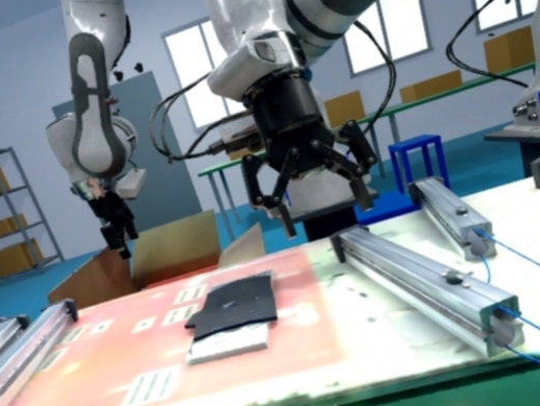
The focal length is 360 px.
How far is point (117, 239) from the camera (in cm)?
83.1
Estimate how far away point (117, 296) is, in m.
0.95
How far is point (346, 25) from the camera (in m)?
0.44
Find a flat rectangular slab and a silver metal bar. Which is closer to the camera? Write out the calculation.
Flat rectangular slab: at (223, 344), depth ≈ 34.8 cm
Silver metal bar: at (470, 320), depth ≈ 24.5 cm
Depths: 24.5 < 34.8
Answer: silver metal bar
